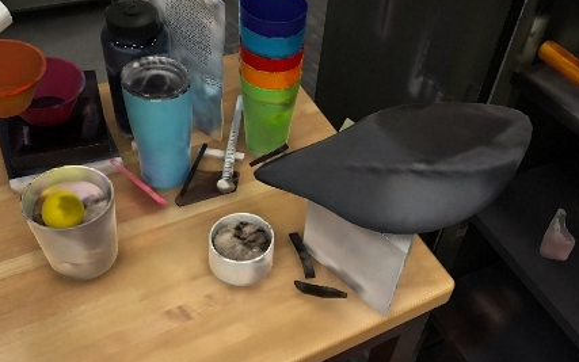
- I need to know: is the beige cup @ x=79, y=250 nearer the camera than the white syringe @ x=225, y=183 is?
- yep
- Tell me the distance from the viewpoint to the point at x=397, y=65. [centimeters]
- Its depth is about 127.8 cm.
- How far would I have to move to get from the point at x=236, y=286 to the point at x=267, y=57 in a straight line? [centimeters]
- Somewhere around 30.5 cm.
- Camera-to-point at x=267, y=57 range? [centimeters]
- 86.0 cm, roughly.
- Work out how far the black box @ x=80, y=140 is from the camera's viewpoint. [centimeters]
- 94.8 cm or so.
- The white syringe @ x=225, y=183 is how far from the point at x=53, y=61? [centimeters]
- ~31.5 cm
- What's the camera's distance to the point at x=53, y=61? [centimeters]
- 98.5 cm, roughly.
- Quick one: the point at x=530, y=284 or the point at x=236, y=286, which is farther out from the camera?
- the point at x=530, y=284
